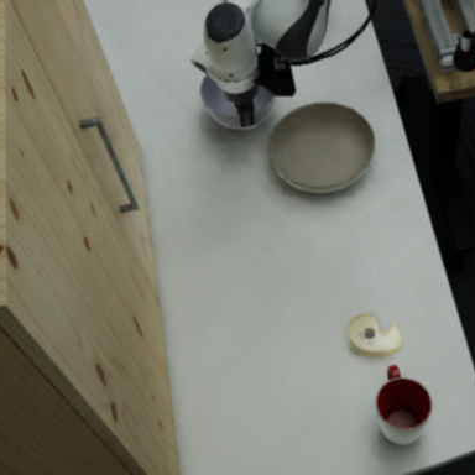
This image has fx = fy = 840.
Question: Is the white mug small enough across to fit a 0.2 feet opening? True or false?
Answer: False

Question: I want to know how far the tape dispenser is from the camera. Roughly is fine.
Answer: 5 feet

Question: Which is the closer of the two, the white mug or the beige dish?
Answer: The white mug

